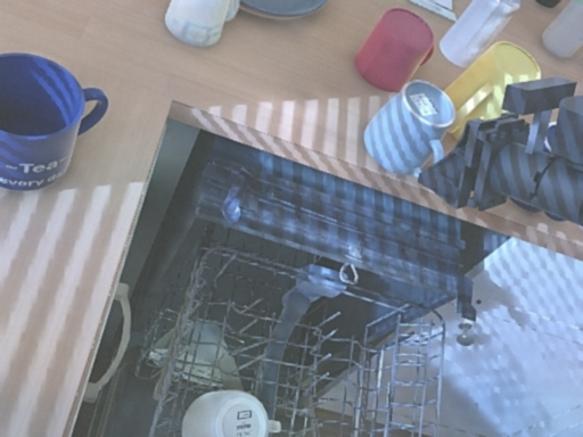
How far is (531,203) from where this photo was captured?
678 millimetres

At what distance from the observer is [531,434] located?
1.510m

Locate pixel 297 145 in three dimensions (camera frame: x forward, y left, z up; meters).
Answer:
(0.799, -0.008, 0.090)

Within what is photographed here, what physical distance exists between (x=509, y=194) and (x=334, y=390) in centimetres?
84.9

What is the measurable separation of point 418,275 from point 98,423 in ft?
2.047

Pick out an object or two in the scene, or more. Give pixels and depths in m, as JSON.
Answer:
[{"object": "red mug", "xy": [407, 50], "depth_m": 0.859}, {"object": "dishwasher rack", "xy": [305, 286], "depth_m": 0.962}, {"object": "light blue mug", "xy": [399, 140], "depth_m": 0.798}]

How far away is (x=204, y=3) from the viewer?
0.775 m

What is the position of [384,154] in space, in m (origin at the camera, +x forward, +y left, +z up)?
(0.818, -0.116, 0.081)

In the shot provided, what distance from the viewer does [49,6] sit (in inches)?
30.14

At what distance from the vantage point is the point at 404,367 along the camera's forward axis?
1.305 metres

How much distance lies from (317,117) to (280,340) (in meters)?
0.353

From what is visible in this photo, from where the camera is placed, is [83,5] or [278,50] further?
[278,50]

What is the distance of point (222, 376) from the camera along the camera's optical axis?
1.061m

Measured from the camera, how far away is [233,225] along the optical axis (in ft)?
2.614

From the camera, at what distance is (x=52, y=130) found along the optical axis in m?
0.664

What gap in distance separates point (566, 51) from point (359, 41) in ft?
1.373

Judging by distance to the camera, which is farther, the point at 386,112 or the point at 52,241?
the point at 386,112

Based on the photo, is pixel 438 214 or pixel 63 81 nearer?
pixel 63 81
